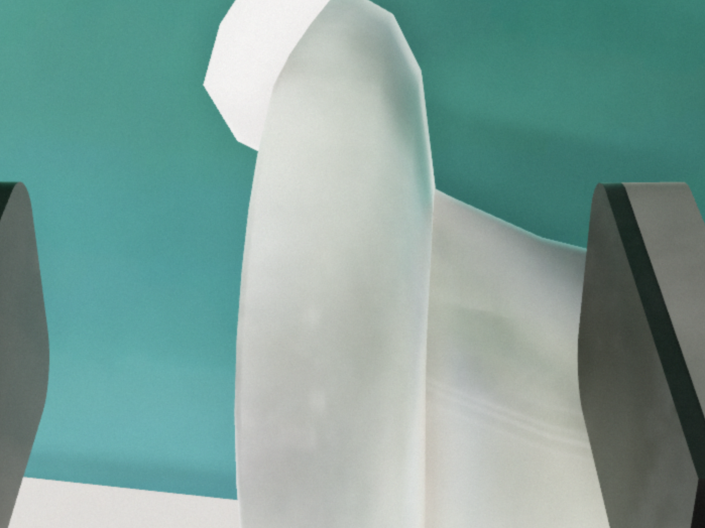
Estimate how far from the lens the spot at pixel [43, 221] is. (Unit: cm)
About 18.5 cm from the camera.
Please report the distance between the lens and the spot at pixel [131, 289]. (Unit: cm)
Roughly 19.0 cm from the viewpoint.
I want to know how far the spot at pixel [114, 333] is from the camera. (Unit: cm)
Its depth is about 19.3 cm.
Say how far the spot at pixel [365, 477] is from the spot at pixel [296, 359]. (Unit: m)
My estimate is 0.012 m.
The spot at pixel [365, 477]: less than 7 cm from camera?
No.
